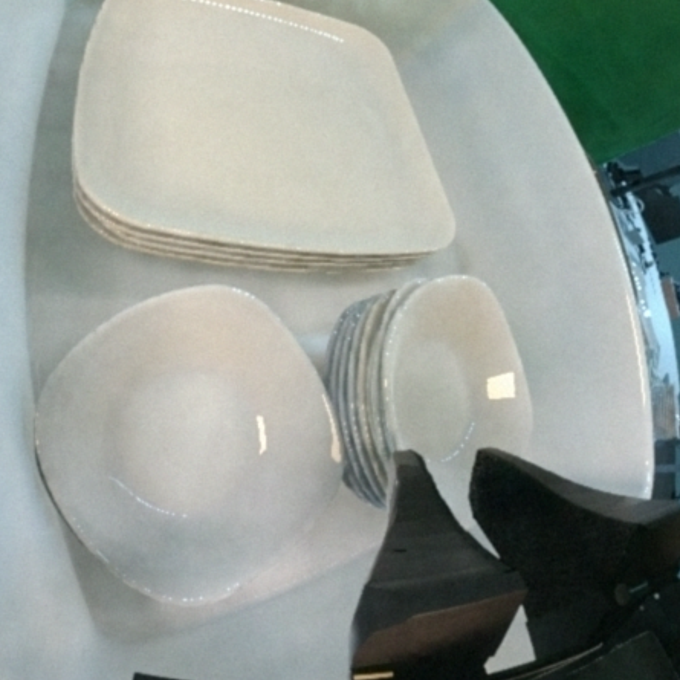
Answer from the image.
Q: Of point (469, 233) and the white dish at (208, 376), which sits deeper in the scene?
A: Point (469, 233)
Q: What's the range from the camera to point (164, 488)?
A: 15.4cm
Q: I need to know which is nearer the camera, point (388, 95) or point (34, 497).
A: Point (34, 497)
